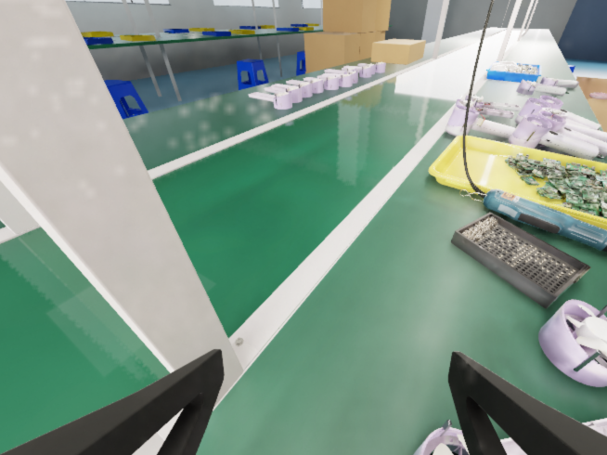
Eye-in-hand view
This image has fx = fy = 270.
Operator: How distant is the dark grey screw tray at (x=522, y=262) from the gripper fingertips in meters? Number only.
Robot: 0.342
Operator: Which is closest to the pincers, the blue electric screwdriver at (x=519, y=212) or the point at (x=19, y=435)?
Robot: point at (x=19, y=435)
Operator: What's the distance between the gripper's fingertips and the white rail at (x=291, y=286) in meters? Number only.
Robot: 0.232
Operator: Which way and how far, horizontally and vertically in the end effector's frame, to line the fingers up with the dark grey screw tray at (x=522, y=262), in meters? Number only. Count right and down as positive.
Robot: [0.235, 0.060]
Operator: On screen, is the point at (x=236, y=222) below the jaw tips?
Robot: no
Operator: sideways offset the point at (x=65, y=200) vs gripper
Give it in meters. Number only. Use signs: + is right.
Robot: -0.101
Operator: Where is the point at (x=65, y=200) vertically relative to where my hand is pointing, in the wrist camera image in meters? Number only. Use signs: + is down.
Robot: -0.063
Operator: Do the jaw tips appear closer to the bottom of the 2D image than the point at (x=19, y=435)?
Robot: no
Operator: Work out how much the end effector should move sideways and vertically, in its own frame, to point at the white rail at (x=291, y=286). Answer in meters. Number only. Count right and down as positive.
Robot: [-0.062, 0.081]
